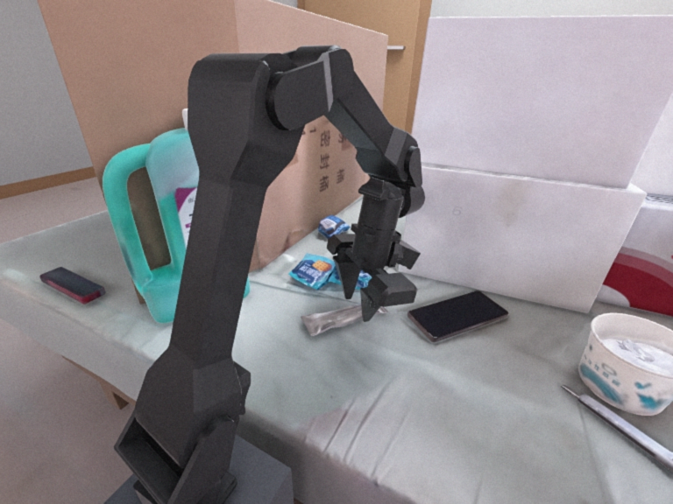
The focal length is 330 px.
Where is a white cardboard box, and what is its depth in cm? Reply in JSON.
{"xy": [562, 235], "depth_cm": 54.2}
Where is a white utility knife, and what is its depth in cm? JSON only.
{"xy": [605, 412], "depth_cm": 40.0}
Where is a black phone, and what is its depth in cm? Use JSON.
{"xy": [441, 319], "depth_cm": 54.2}
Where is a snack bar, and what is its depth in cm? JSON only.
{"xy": [334, 320], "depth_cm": 52.2}
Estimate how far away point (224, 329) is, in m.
0.261
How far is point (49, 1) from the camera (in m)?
0.367
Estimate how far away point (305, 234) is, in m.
0.809
